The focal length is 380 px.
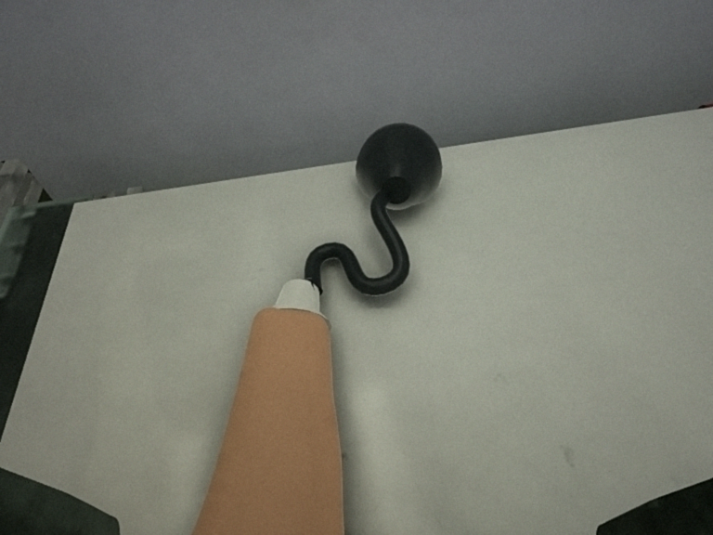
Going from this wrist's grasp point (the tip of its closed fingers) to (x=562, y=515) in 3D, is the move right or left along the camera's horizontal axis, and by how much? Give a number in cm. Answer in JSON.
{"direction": "right", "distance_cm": 8.2}

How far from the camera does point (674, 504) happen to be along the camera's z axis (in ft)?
0.18

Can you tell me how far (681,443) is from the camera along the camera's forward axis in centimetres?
16.9

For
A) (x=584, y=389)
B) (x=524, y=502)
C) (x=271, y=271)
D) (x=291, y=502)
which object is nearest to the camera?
(x=291, y=502)

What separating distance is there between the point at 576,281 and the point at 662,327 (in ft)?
0.15

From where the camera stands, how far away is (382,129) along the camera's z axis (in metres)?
0.25

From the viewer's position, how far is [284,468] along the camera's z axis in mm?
133

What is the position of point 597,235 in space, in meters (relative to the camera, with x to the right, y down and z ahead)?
(0.159, -0.021, 0.251)

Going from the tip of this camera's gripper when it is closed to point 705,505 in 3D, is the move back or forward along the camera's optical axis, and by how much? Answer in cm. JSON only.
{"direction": "back", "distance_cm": 2.2}

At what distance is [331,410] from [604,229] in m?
0.22

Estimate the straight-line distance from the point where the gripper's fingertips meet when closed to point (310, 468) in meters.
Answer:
0.07

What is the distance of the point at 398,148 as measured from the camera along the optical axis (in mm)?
239

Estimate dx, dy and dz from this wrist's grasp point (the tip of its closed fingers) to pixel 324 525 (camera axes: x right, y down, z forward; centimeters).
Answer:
(-1.0, 3.9, 5.2)

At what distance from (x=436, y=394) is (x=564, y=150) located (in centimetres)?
24.4

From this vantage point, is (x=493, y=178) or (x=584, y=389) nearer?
(x=584, y=389)

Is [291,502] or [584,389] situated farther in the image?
[584,389]

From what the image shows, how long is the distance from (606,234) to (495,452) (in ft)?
0.56

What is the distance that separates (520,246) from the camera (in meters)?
0.24

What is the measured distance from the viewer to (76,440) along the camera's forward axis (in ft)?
0.55

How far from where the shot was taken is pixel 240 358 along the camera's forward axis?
0.19 m

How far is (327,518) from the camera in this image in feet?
0.41

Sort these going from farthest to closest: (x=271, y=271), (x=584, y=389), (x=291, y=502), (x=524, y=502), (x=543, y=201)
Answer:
(x=543, y=201) > (x=271, y=271) > (x=584, y=389) > (x=524, y=502) > (x=291, y=502)

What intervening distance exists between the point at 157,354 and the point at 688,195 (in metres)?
0.37

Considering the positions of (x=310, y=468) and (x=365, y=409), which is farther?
(x=365, y=409)

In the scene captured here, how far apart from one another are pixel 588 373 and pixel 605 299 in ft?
0.17

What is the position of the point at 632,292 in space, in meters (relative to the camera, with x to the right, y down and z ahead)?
(0.161, 0.014, 0.222)

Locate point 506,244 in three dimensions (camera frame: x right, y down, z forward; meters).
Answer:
(0.097, -0.015, 0.245)
